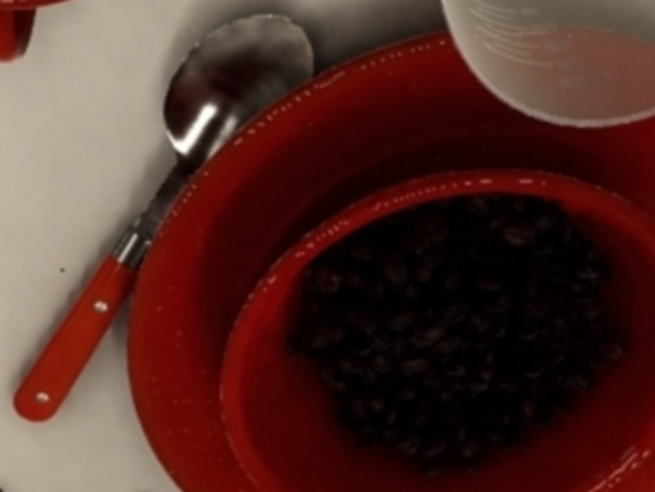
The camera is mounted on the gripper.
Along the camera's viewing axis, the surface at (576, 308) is 34.1 cm out.
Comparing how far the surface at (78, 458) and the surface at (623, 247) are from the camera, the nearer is the surface at (623, 247).
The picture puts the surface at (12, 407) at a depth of 35.6 cm.
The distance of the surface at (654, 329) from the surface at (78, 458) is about 23.9 cm.
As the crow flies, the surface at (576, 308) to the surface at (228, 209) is 14.0 cm.
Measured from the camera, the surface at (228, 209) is 29.5 cm away.
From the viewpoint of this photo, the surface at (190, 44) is 28.8 cm away.
